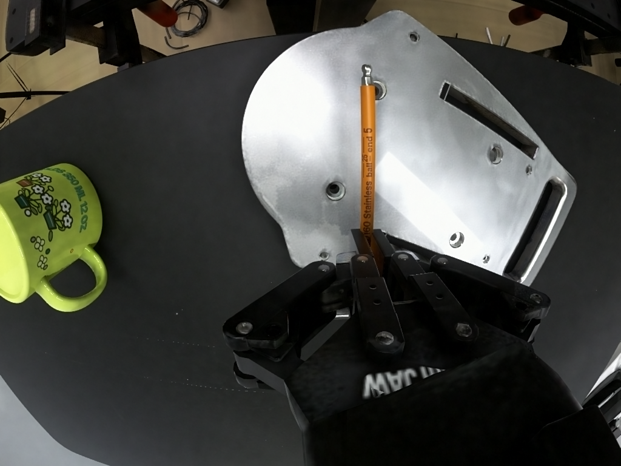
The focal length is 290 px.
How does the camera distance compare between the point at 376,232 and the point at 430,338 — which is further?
the point at 376,232

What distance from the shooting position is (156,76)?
0.566 ft

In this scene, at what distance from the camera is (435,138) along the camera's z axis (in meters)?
0.175

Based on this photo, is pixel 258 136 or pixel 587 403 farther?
pixel 587 403

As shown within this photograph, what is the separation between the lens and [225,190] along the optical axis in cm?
20.6

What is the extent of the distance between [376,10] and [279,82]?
0.907 metres

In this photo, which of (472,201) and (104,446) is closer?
(472,201)

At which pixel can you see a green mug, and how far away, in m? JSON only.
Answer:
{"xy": [45, 206], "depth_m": 0.142}

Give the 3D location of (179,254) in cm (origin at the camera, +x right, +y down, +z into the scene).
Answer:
(-10.7, 1.8, 22.4)

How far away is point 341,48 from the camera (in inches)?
6.06

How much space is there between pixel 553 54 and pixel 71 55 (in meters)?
1.443

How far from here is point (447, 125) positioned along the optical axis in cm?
17.1

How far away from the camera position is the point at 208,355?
0.265m

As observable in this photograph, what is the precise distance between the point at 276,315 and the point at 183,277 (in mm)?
165

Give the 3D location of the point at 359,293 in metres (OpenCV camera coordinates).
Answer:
(0.017, 0.021, 0.100)

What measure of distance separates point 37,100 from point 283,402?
4.825 feet

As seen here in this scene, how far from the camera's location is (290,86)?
0.532 feet

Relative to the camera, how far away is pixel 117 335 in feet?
0.845
